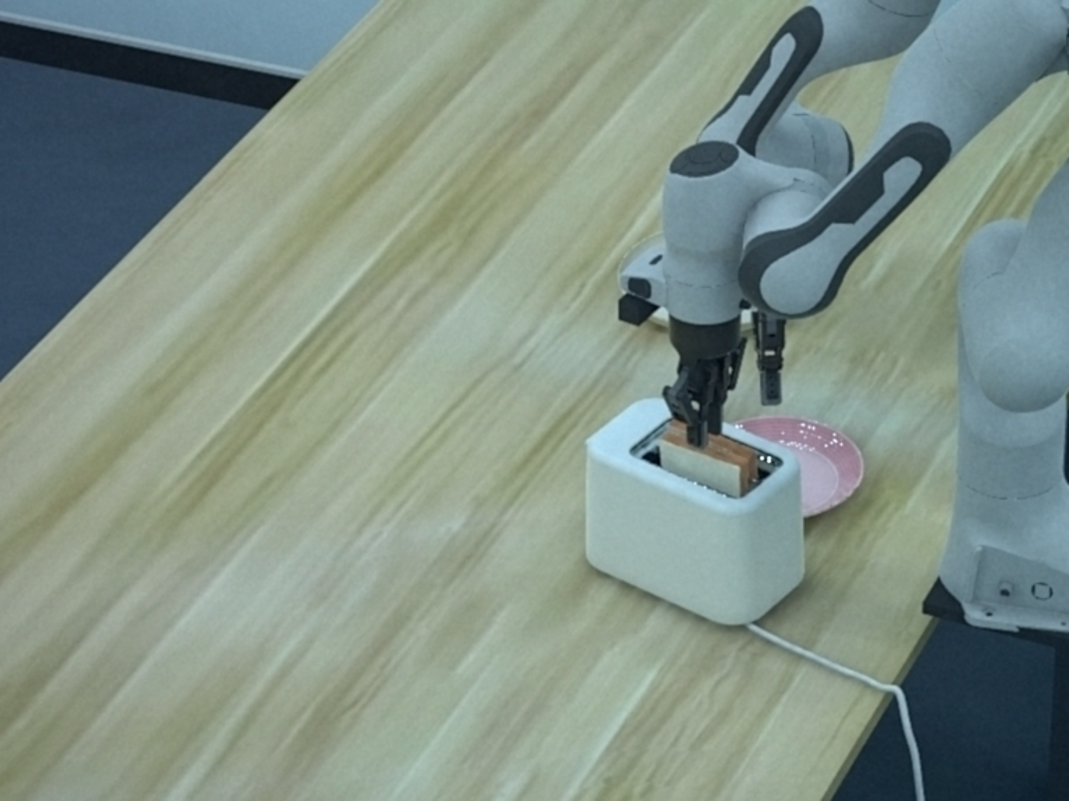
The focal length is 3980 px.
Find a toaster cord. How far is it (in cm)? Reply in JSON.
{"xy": [887, 689], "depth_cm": 414.0}
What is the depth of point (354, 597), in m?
4.31
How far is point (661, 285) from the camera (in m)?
4.05
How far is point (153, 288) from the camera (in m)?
4.82
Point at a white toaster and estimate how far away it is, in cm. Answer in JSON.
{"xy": [738, 554], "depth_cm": 418.1}
